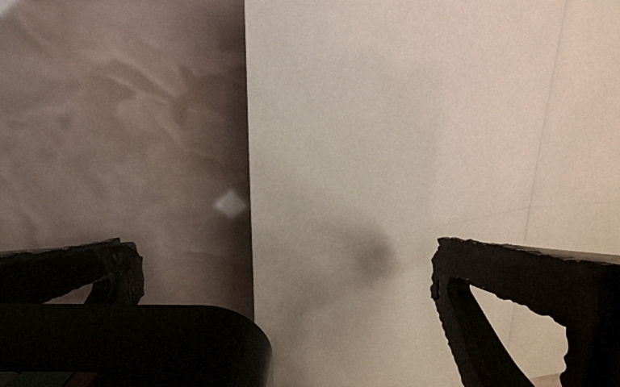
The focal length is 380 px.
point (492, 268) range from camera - 0.079 metres
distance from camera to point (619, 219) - 0.183 metres
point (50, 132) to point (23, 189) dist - 0.021 metres
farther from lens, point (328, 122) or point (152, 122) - Point (152, 122)
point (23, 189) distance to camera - 0.127 metres
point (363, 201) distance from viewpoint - 0.123 metres
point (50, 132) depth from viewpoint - 0.124 metres
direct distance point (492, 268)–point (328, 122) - 0.058 metres
